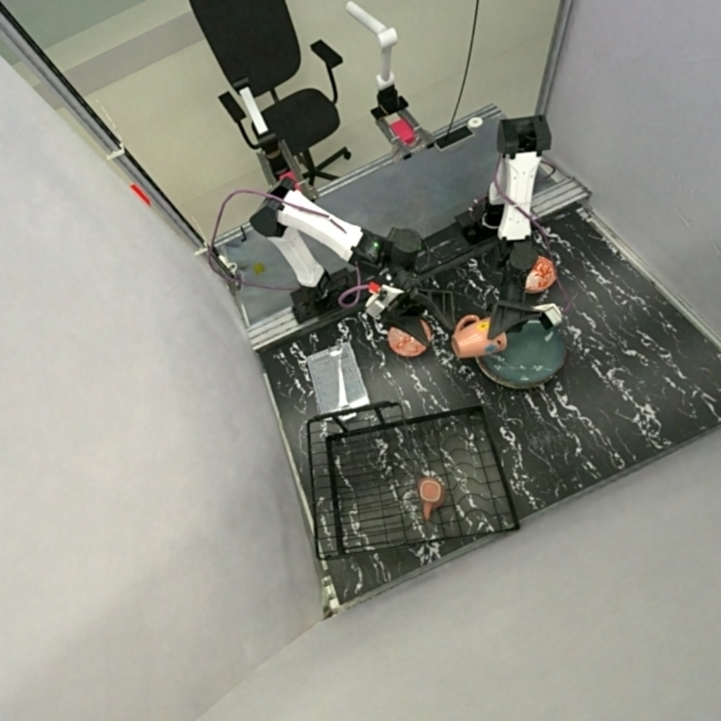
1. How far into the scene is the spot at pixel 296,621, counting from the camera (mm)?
697
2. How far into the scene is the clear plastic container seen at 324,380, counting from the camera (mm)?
1020
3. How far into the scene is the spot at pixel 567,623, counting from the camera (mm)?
202
